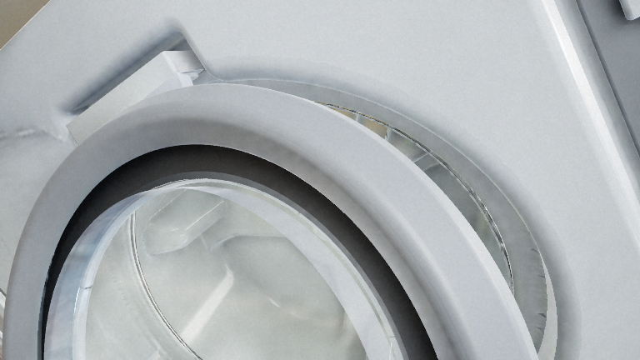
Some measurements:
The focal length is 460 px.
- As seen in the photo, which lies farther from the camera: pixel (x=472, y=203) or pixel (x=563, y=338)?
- Pixel (x=472, y=203).
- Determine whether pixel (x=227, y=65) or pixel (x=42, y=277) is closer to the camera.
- Pixel (x=227, y=65).
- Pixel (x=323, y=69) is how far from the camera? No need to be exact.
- 7 inches.
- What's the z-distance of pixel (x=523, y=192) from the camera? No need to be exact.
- 7 inches.
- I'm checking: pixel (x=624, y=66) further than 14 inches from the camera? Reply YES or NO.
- NO.
